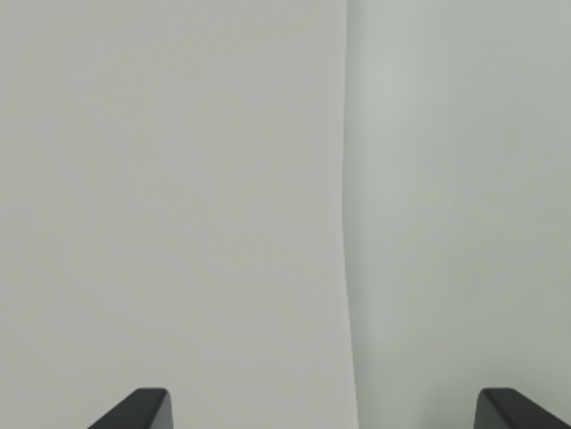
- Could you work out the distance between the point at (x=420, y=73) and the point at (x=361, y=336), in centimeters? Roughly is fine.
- 5 cm.
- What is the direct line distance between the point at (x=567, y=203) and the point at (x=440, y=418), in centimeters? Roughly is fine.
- 4 cm.
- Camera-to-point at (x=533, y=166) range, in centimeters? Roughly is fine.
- 10 cm.
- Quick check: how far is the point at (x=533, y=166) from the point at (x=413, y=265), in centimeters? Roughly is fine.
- 3 cm.
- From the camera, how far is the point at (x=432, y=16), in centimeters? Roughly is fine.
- 10 cm.
